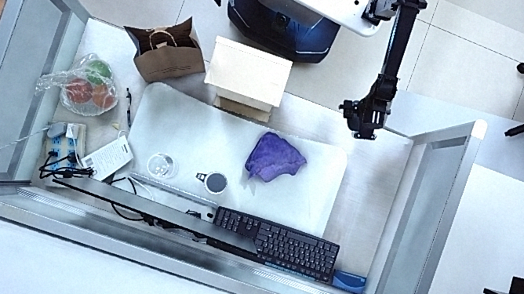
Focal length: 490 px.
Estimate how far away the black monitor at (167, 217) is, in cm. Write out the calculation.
Physical size ≈ 54.3 cm
Endpoints: (58, 178), (256, 250)
Size in the image = √((256 - 58)² + (250 - 178)²) = 211 px
Distance from the camera = focal length · physical size / size in the image = 490 · 54.3 / 211 = 126.1 cm
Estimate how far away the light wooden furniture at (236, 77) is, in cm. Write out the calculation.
Physical size ≈ 19.6 cm
Endpoints: (208, 68), (283, 92)
Size in the image = √((283 - 208)² + (92 - 68)²) = 79 px
Distance from the camera = focal length · physical size / size in the image = 490 · 19.6 / 79 = 121.6 cm
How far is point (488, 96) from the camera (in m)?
2.623
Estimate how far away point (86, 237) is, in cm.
125.1
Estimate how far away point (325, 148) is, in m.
1.705
